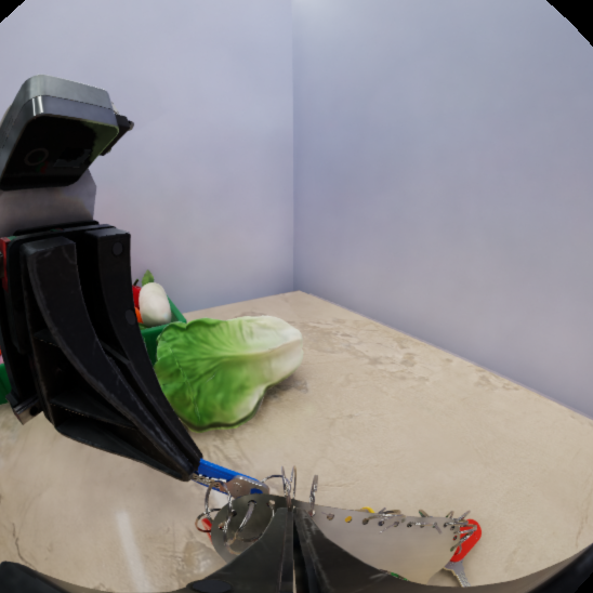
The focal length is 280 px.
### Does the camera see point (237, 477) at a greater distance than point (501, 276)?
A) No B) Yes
A

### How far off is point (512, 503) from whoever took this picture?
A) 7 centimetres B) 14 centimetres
B

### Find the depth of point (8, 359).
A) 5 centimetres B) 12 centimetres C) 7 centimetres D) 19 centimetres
C

